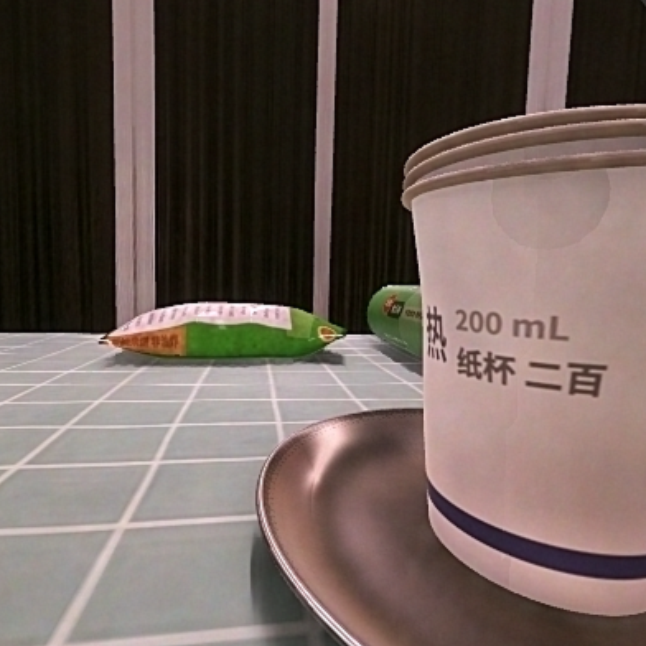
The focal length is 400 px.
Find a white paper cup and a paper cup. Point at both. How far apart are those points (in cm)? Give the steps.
White paper cup: pixel (546, 397), depth ≈ 7.6 cm
Paper cup: pixel (501, 126), depth ≈ 7.3 cm
Offset across the image ≈ 5.1 cm
Depth offset = 7.6 − 7.3 = 0.3 cm
Distance = √(offset across the image² + depth offset²) = √(5.1² + 0.3²) = 5.1 cm
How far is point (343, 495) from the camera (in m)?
0.12
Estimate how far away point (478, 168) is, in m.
0.08
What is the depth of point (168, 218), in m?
0.71
